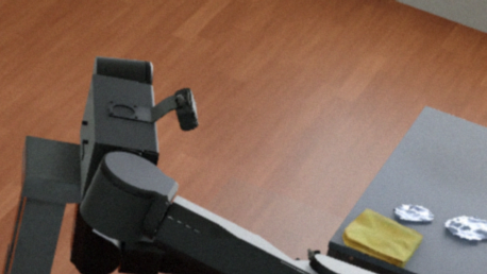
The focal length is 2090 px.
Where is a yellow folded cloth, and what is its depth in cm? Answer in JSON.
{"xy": [392, 239], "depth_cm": 435.1}
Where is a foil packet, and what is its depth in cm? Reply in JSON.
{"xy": [412, 215], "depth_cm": 447.2}
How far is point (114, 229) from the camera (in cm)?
344.7
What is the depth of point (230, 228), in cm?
345.9
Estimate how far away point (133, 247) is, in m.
4.016
